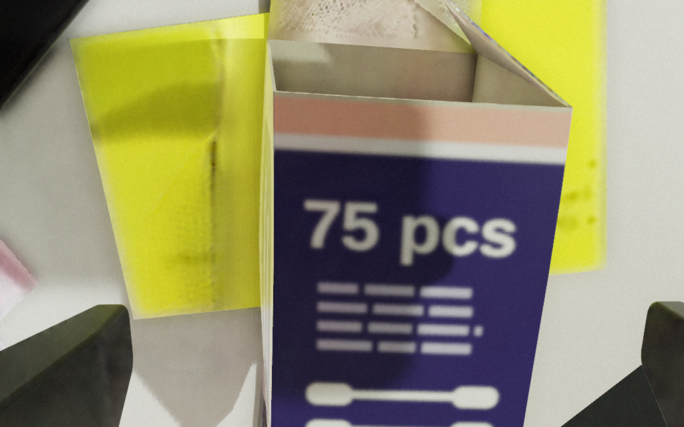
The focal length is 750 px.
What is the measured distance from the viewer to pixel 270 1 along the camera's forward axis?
176mm

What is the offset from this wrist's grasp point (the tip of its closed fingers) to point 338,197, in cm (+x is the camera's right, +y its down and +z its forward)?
(-0.8, -2.1, 2.8)

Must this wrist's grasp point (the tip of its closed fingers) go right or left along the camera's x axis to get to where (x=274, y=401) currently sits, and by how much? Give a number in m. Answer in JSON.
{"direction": "left", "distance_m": 0.021}

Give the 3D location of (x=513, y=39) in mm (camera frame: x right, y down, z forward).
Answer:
(41, -42, 182)

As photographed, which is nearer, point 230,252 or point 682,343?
point 682,343

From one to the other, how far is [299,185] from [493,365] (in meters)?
0.055

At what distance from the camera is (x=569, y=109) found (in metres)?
0.133

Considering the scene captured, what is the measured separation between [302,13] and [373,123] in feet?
0.183

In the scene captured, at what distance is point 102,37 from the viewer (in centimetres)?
18.1

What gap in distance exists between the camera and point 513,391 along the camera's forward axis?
0.155 m

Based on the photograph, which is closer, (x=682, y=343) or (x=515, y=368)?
(x=682, y=343)

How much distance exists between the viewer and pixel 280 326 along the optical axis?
0.485ft

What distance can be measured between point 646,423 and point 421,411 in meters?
0.303

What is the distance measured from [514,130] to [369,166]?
26mm

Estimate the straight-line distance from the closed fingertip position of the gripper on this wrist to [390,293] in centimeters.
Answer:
3.5

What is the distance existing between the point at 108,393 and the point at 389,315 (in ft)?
0.209

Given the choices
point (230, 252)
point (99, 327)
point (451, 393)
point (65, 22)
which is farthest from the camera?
point (230, 252)

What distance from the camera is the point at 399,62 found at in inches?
7.17

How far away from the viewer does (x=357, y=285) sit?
145mm

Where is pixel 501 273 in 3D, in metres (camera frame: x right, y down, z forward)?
(0.031, 0.011, 0.144)

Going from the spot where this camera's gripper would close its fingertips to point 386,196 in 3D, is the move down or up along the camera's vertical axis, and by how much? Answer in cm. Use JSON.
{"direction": "up", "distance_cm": 2.1}

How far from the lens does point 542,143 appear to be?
5.32 inches

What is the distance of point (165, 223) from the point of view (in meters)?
0.197

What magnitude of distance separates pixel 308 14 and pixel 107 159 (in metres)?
0.063

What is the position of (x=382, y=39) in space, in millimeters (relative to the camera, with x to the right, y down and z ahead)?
(10, -42, 180)

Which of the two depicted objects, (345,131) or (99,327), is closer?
(99,327)

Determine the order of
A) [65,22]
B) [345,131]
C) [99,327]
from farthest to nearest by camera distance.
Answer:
[65,22] > [345,131] > [99,327]
